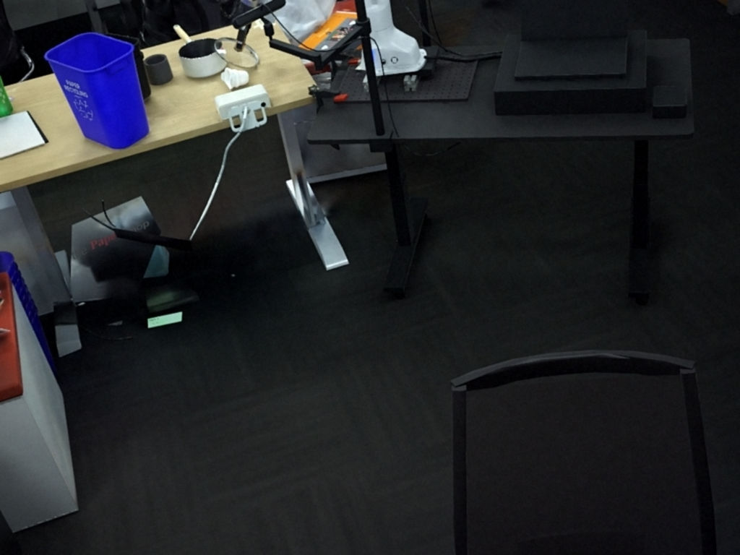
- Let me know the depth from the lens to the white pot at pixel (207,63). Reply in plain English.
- 3.76 m, roughly.
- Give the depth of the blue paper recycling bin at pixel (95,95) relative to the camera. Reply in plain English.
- 3.32 m or so.
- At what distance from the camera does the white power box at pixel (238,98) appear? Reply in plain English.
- It's 3.51 m away.
